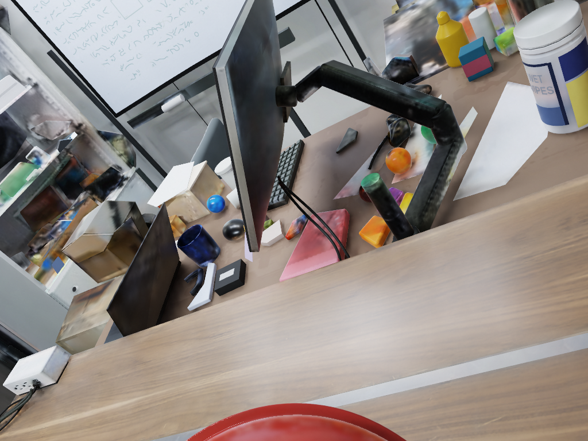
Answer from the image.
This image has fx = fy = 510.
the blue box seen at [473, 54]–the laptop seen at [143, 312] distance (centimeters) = 100.0
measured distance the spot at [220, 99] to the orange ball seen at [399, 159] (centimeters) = 48.7
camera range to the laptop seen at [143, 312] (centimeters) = 118.7
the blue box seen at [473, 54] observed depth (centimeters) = 122.2
